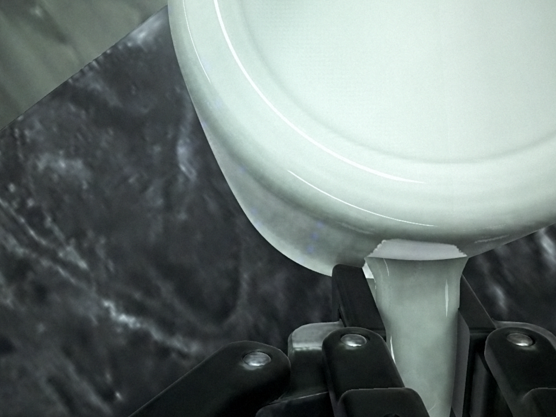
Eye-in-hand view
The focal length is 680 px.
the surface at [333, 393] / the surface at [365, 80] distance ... 0.054 m
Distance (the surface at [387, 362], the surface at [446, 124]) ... 0.042 m
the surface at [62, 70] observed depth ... 1.269 m
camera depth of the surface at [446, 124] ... 0.118 m
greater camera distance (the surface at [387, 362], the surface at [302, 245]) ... The surface at [302, 245]
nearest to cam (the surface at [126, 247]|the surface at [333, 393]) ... The surface at [333, 393]
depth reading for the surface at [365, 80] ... 0.120 m
